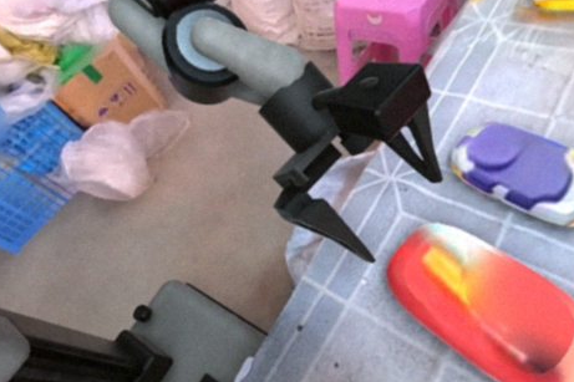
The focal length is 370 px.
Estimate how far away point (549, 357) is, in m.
0.256
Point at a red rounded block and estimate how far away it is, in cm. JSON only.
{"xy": [550, 358], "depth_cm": 25.5}
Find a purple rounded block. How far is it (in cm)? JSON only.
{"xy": [527, 177], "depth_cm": 33.0}
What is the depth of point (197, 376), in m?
0.871
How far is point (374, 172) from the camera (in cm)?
41.0
